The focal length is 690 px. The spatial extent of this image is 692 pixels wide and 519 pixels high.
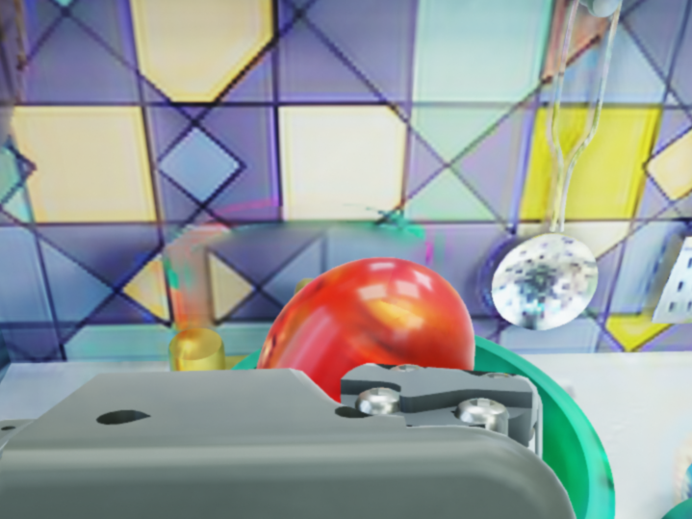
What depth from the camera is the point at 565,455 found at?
6.88 inches

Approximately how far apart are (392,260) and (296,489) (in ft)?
0.267

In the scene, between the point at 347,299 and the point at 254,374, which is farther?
the point at 347,299

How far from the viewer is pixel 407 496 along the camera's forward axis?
0.054 meters

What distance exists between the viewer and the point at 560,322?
312 mm

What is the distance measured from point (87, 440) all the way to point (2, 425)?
3.6cm

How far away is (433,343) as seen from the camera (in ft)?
0.409

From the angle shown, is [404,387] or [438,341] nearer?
[404,387]

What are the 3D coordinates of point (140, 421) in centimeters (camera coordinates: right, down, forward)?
(-1.8, 1.4, 6.0)

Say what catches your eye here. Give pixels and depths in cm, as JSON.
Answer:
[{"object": "silver skimmer", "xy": [546, 262], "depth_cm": 30.2}]

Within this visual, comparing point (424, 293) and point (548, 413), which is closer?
point (424, 293)

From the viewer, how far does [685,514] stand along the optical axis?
246 mm

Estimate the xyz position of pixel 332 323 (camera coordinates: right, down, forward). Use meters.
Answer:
(-0.002, 0.012, 0.127)

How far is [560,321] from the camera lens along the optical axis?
1.025 ft

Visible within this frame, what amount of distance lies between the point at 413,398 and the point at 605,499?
106 millimetres

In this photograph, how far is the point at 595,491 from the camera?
15.2cm

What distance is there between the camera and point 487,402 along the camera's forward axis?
65mm
